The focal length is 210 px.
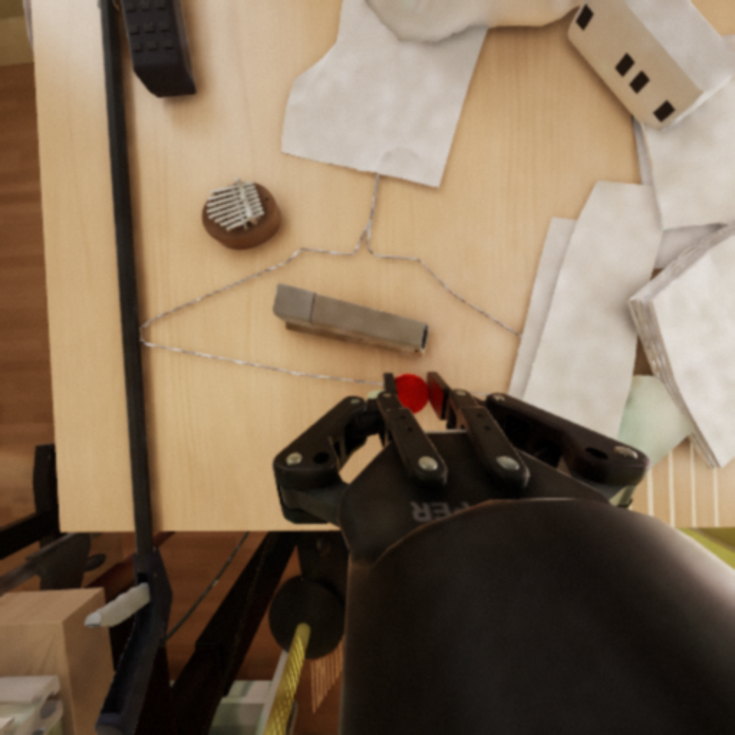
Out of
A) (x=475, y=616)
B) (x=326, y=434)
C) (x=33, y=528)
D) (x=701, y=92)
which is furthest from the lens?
(x=33, y=528)

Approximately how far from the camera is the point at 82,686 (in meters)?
0.20

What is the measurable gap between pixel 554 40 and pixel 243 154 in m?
0.31

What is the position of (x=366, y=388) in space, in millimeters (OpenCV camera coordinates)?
(-1, 21, 211)

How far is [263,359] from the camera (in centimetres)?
21.6

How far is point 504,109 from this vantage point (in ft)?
0.66

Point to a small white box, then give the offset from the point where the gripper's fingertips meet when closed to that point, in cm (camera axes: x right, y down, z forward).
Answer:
(681,75), offset (20.7, -23.6, -0.6)

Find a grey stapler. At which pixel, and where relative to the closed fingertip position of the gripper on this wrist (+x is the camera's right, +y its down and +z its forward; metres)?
(356, 322), offset (-0.041, -0.048, -0.002)

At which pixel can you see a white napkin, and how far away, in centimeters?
(359, 125), 20.7 centimeters

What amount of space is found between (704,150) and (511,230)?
0.16m

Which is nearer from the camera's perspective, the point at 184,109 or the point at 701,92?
the point at 701,92

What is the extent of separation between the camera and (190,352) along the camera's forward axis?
21.7 centimetres

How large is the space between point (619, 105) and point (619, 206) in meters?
0.10

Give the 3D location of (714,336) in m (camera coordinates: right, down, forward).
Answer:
(0.293, -0.026, 0.181)

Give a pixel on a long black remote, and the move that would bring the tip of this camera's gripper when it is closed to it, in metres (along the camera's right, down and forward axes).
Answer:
[157,66], offset (-0.224, -0.286, 0.025)

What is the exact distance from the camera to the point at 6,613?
0.20 meters

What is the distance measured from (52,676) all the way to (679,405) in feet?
1.95

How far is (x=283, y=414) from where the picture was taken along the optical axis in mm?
215

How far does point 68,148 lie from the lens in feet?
0.74

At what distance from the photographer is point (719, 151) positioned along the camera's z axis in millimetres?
177

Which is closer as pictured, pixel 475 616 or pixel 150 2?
pixel 475 616
